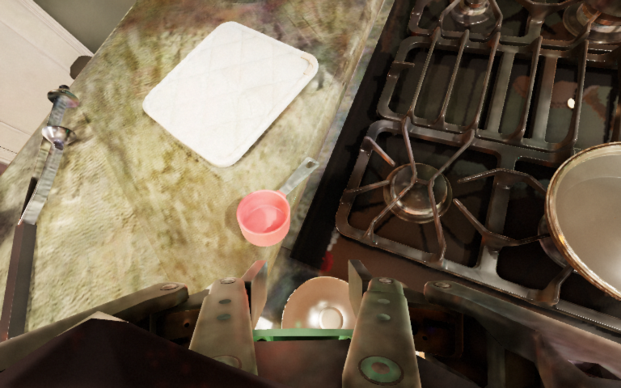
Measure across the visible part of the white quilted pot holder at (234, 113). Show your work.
Physical span ≈ 20.3 cm
Edge pixels: (180, 141), (273, 38)
Span in the image = √((273 − 180)² + (141 − 38)²) = 139 px
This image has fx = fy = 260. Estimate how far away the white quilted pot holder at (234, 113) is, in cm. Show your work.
Distance from the camera = focal length × physical span ÷ span in the image = 260 × 20.3 ÷ 139 = 38.0 cm
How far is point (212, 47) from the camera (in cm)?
40.5
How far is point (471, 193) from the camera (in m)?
0.423
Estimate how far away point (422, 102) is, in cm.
50.1
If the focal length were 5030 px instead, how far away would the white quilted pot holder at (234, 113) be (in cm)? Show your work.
Distance from the camera = focal length × physical span ÷ span in the image = 5030 × 20.3 ÷ 139 = 734.6 cm
